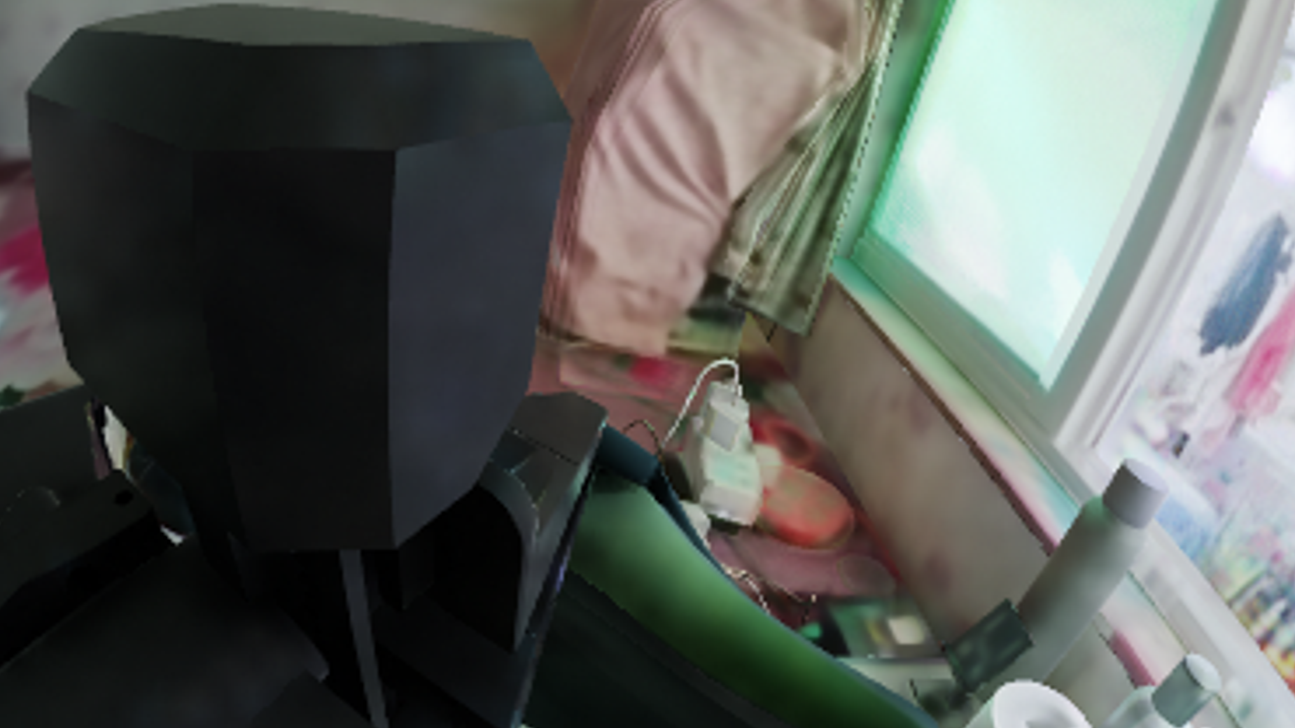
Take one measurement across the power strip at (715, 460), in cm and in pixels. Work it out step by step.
True size ≈ 9.8 cm
Edge pixels: (686, 466), (755, 453)
Apparent size = √((755 - 686)² + (466 - 453)²) = 70 px
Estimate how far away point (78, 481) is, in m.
0.083
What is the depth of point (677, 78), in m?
1.127
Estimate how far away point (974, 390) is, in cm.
100.0
